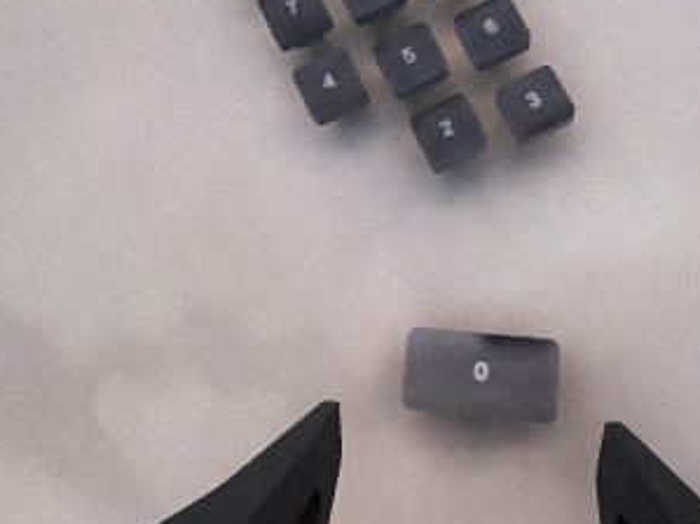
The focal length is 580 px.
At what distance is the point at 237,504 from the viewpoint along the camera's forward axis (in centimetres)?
7.6

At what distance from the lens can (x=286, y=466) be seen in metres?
0.085

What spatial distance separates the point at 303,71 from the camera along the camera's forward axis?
147 mm

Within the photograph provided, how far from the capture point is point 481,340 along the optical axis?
0.130 metres

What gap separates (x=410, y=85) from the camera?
0.140 metres

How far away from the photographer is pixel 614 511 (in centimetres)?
9.2

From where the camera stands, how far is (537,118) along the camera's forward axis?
13.3 cm

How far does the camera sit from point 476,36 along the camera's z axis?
0.454 ft

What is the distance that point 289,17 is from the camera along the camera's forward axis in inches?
5.92
